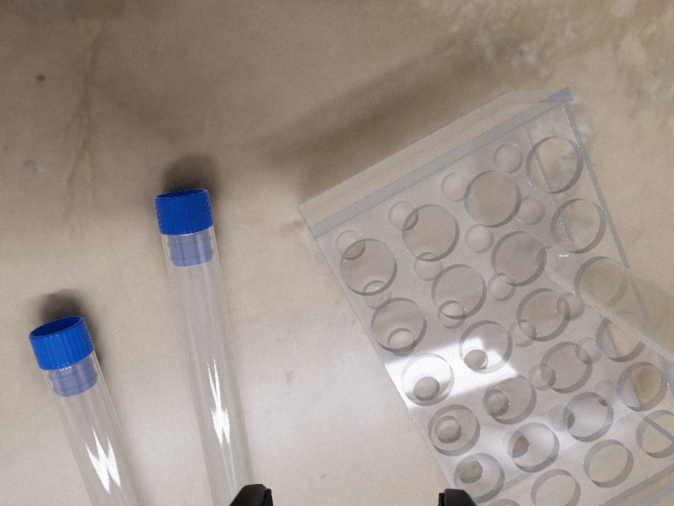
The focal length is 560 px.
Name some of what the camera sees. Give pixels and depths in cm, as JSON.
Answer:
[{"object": "clear test tube rack", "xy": [464, 207], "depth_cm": 15.0}]

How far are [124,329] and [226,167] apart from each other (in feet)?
0.199

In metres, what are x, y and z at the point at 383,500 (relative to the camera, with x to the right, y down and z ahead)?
(0.017, 0.090, 0.206)

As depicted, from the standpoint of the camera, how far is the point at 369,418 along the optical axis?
19.8 cm

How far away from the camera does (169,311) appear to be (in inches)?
7.03

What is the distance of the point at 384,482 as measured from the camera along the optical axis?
0.671 ft

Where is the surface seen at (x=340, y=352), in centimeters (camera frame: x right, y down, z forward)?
(0.1, 3.4, 19.1)

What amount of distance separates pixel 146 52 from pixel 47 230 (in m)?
0.060

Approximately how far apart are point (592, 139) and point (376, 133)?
73mm

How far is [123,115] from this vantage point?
16.4 centimetres

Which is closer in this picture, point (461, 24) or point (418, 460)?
point (461, 24)

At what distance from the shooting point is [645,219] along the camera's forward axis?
196 mm

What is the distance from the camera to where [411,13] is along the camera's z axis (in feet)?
0.555

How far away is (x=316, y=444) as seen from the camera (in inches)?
7.76

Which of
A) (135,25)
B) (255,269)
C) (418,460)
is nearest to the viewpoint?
(135,25)

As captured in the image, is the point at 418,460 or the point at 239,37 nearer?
the point at 239,37

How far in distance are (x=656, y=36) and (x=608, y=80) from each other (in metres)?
0.021

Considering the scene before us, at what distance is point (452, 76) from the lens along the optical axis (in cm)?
17.5
